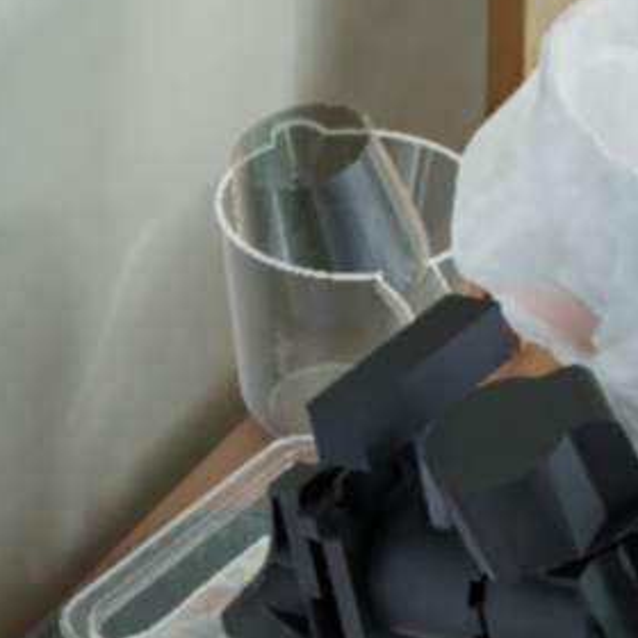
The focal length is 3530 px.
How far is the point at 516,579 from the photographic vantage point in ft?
4.326

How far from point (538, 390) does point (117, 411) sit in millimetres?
448

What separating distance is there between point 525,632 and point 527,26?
0.476m

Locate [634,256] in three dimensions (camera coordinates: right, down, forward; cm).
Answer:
(12.2, -2.4, 136.9)

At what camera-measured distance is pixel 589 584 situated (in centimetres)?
128.9

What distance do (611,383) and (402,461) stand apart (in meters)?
0.093

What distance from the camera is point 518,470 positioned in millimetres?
1258

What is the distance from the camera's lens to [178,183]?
5.496 ft

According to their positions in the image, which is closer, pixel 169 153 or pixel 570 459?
pixel 570 459

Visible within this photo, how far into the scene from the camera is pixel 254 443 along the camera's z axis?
1743 mm

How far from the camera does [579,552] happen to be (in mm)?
1282

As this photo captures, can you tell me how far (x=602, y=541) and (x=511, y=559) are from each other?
0.112 feet

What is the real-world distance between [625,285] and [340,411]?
14.4cm

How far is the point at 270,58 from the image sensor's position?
1724mm

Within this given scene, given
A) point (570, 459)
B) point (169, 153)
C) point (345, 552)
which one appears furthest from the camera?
point (169, 153)

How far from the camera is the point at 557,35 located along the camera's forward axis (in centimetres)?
141.7

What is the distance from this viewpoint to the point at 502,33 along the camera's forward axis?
1.723 m

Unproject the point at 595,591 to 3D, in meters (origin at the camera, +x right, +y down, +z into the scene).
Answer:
(0.102, 0.100, 1.293)

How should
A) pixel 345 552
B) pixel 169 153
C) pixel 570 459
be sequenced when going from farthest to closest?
pixel 169 153 > pixel 345 552 > pixel 570 459

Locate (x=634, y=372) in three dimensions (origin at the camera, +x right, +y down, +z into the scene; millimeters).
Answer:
(124, 21, 1388)

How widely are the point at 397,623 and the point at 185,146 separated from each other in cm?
37.4
